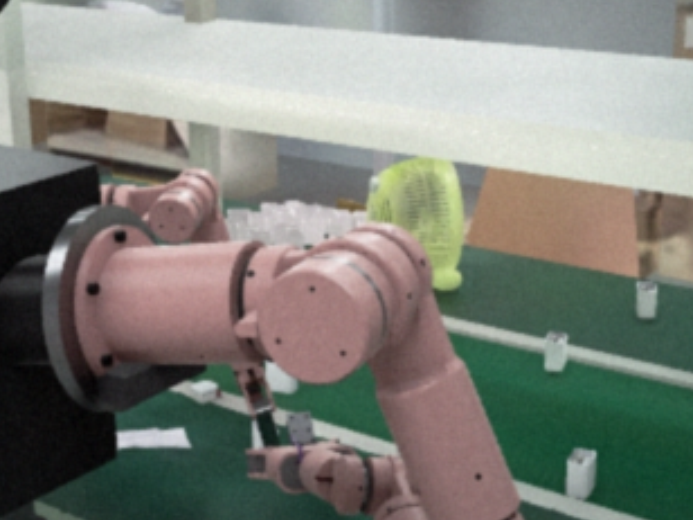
Query: am i right that pixel 160,257 is further from camera than the white cloth at 142,437
A: Yes
B: No
Result: B: No
Query: Say the depth of pixel 453,201.
A: 3.32 m
B: 2.37 m
Result: B: 2.37 m
Query: If I drew a straight line from the white cloth at 142,437 to pixel 160,257, how long would it be?
A: 0.45 m
B: 0.84 m
C: 2.88 m
D: 1.56 m
Result: B: 0.84 m
Query: What distance separates pixel 241,296 from the camera?
A: 2.09 m
B: 4.23 m
C: 0.51 m
D: 1.03 m
Result: D: 1.03 m
Query: Could you tell me how far apart pixel 498,462 and pixel 561,350 really are?
A: 1.02 m
B: 2.22 m
Result: A: 1.02 m
Query: Find the distance between pixel 561,350 and the camera.
A: 2.08 m
B: 1.38 m
Result: A: 2.08 m
Query: Which one is closer to the lens, pixel 498,462 or pixel 338,426, in this image?
A: pixel 498,462
B: pixel 338,426
Result: A: pixel 498,462
